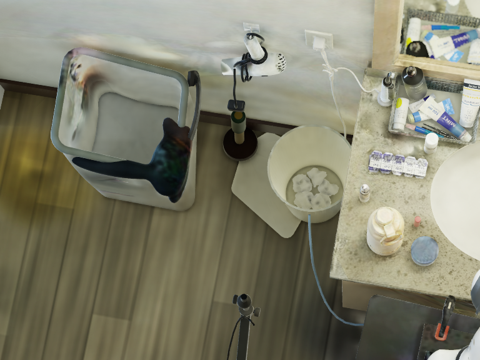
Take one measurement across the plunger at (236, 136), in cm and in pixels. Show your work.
Physical size ~ 10.4 cm
Edge pixels: (224, 136), (256, 136)
Apparent size = 256 - 224 = 32 px
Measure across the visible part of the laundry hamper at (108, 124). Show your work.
Physical size ~ 40.9 cm
Edge pixels: (53, 114), (196, 141)
Apparent size = sqrt((196 - 53)**2 + (141 - 114)**2) = 146 px
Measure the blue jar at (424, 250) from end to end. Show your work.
Physical size ~ 7.8 cm
Edge pixels: (424, 236), (424, 266)
Apparent size = 266 - 236 = 30 px
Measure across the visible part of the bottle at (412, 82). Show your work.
Physical size ~ 5.4 cm
Edge pixels: (404, 85), (424, 80)
Apparent size = sqrt((424 - 404)**2 + (85 - 80)**2) = 21 px
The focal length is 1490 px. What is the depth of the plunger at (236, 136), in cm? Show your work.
Depth = focal length * physical size / apparent size = 1490 * 10.4 / 32 = 484.2 cm
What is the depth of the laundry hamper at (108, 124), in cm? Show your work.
Depth = focal length * physical size / apparent size = 1490 * 40.9 / 146 = 417.4 cm
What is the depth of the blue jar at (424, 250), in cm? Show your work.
Depth = focal length * physical size / apparent size = 1490 * 7.8 / 30 = 387.4 cm
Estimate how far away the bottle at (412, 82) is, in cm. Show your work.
Depth = focal length * physical size / apparent size = 1490 * 5.4 / 21 = 383.1 cm
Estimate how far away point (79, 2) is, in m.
3.849
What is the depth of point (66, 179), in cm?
483.1
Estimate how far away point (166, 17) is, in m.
3.844
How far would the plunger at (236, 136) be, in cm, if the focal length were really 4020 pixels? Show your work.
Depth = focal length * physical size / apparent size = 4020 * 10.4 / 32 = 1306.5 cm
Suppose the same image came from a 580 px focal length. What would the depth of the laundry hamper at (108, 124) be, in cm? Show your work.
Depth = focal length * physical size / apparent size = 580 * 40.9 / 146 = 162.5 cm
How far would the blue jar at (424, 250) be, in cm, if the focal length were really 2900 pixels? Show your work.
Depth = focal length * physical size / apparent size = 2900 * 7.8 / 30 = 754.0 cm
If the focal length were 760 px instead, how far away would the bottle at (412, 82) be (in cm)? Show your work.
Depth = focal length * physical size / apparent size = 760 * 5.4 / 21 = 195.4 cm
